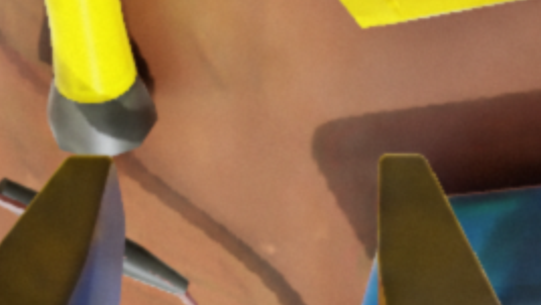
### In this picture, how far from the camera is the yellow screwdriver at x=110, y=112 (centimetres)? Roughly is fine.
Depth: 19 cm.

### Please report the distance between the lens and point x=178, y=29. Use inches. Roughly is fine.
Depth: 7 in.

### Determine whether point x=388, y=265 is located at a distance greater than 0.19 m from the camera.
No

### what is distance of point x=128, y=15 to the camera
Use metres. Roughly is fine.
It's about 0.19 m away.

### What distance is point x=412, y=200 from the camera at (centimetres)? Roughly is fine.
The camera is 13 cm from point x=412, y=200.

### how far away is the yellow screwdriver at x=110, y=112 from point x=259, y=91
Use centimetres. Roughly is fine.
Best guess: 2 cm.

